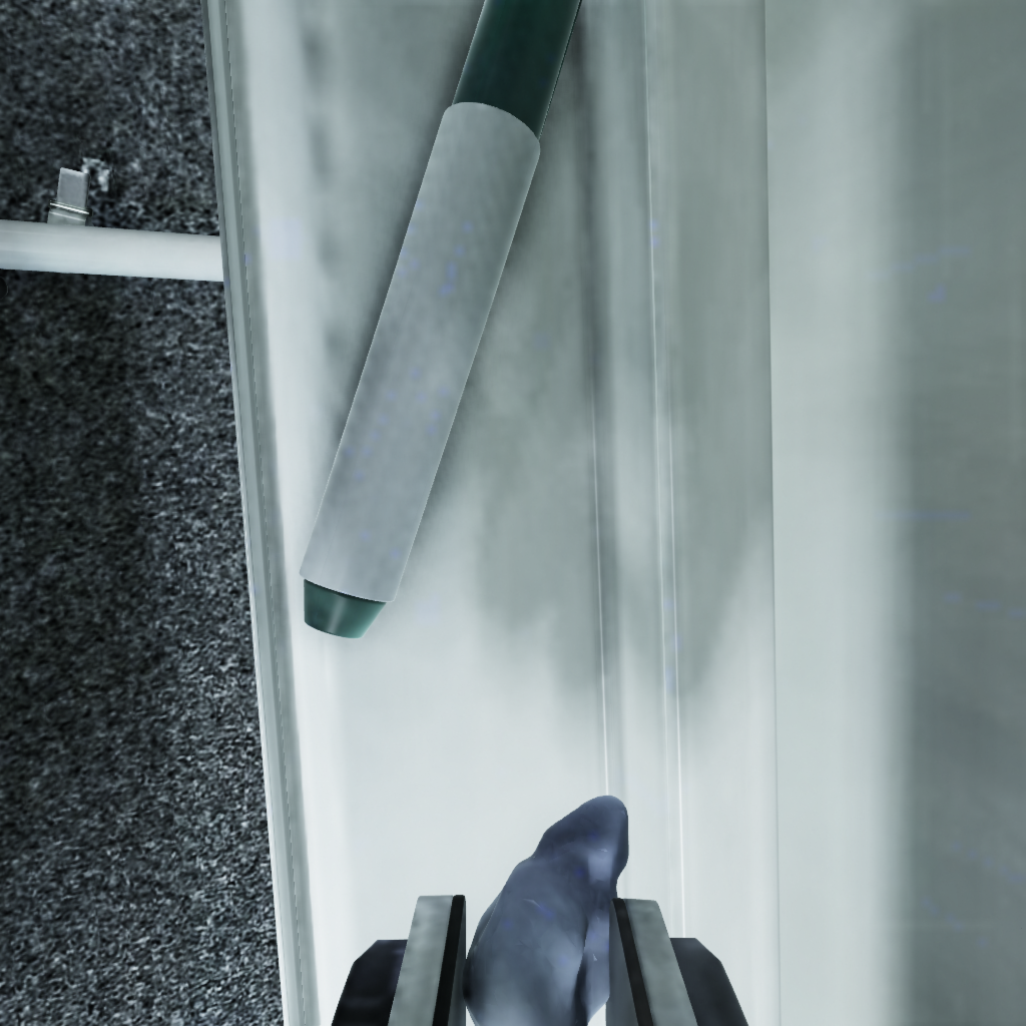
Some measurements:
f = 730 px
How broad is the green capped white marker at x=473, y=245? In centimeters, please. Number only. 1.8
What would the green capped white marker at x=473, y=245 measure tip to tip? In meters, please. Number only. 0.096
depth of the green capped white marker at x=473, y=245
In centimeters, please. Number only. 12.8
